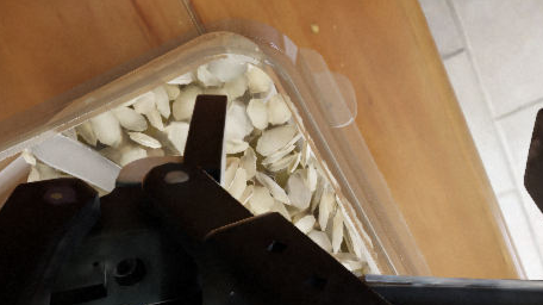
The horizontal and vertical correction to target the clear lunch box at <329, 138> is 0.7 centimeters to the left and 3.1 centimeters down.
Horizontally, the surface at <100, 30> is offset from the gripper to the left.
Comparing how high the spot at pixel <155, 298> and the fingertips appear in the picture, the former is lower.
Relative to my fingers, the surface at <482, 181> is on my right.
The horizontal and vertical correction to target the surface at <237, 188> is 3.9 centimeters to the left and 6.5 centimeters down.
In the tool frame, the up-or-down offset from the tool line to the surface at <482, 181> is 9.0 centimeters down.
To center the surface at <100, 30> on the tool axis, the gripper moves 9.5 centimeters to the left and 1.4 centimeters down.
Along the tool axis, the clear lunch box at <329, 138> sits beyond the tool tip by 5.1 centimeters.
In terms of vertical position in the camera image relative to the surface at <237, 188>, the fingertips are further up.
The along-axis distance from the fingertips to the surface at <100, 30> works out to 11.8 centimeters.
